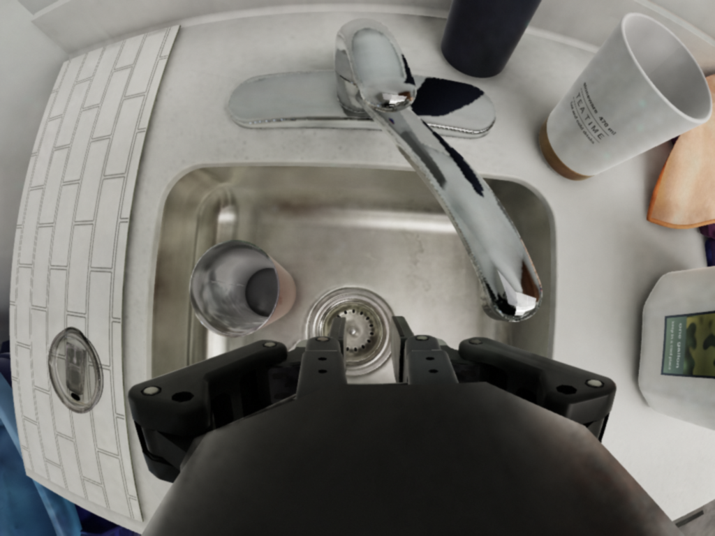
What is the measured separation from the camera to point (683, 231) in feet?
0.934

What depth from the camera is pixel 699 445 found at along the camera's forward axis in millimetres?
256

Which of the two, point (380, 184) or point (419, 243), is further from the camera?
point (419, 243)

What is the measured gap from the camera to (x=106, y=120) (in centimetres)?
30.7

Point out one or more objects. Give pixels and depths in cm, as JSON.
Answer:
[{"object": "white cup", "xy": [583, 135], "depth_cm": 22.1}, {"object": "white mat", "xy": [72, 278], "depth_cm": 29.0}, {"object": "reddish tumbler", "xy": [253, 297], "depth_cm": 43.3}, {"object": "faucet spout", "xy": [489, 238], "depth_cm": 14.4}, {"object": "chrome sink faucet", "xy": [375, 43], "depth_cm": 16.9}]

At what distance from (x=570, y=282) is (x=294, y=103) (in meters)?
0.301

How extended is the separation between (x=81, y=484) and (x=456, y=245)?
0.568 meters

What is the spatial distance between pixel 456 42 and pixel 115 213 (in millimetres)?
373

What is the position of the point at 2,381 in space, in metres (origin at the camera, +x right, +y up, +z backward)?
(-0.619, -0.198, -0.360)

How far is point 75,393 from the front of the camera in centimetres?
27.5

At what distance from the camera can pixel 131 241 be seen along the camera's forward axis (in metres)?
0.298

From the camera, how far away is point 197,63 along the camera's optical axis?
0.316 meters

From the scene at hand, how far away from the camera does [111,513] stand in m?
0.269

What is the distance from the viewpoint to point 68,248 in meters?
0.293

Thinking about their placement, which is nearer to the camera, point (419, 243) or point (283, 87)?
point (283, 87)

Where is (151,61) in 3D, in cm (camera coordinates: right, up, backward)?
(-24.3, 24.3, -31.3)

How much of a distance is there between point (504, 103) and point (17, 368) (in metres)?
0.649

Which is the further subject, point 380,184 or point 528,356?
point 380,184
